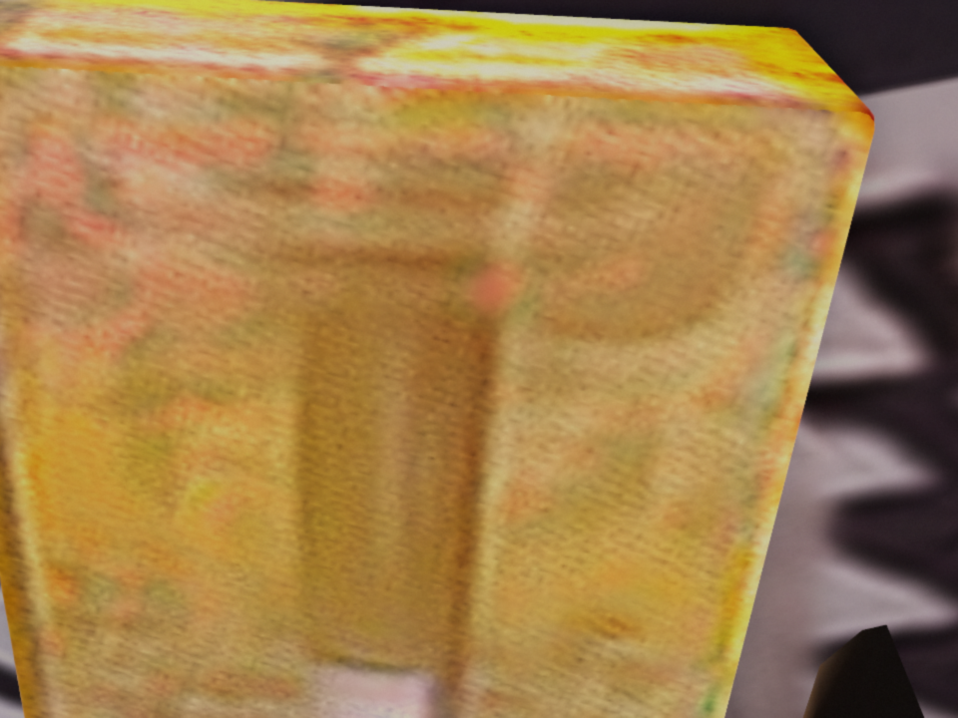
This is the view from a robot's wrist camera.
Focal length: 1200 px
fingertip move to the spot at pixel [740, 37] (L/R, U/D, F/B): Right: 1 inch, up: 2 inches and forward: 1 inch.
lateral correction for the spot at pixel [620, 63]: Right.
